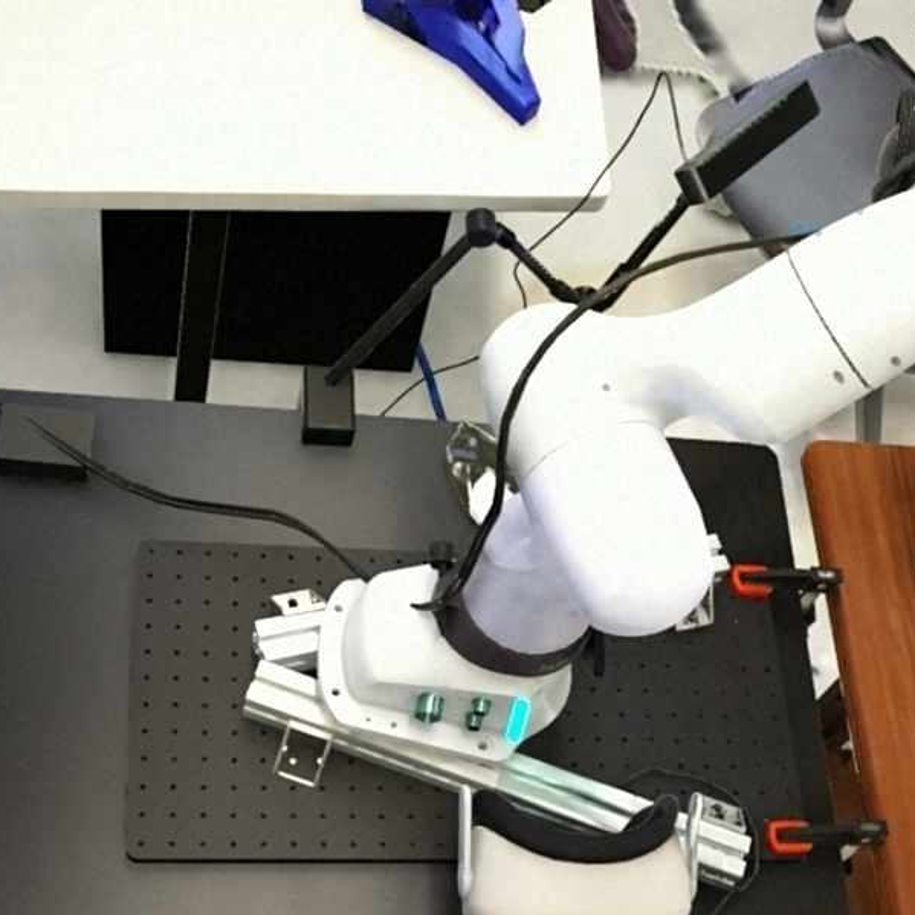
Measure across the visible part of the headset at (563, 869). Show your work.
True size ≈ 19.6 cm
Edges: (458, 866), (696, 874)
Size in the image = √((696 − 458)² + (874 − 866)²) = 238 px
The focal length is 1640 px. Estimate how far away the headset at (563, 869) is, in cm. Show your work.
Distance = focal length × true size ÷ size in the image = 1640 × 19.6 ÷ 238 = 135.1 cm
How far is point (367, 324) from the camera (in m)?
2.497
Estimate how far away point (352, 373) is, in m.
1.617
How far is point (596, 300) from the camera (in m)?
1.067
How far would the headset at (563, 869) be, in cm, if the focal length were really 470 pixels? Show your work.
Distance = focal length × true size ÷ size in the image = 470 × 19.6 ÷ 238 = 38.7 cm
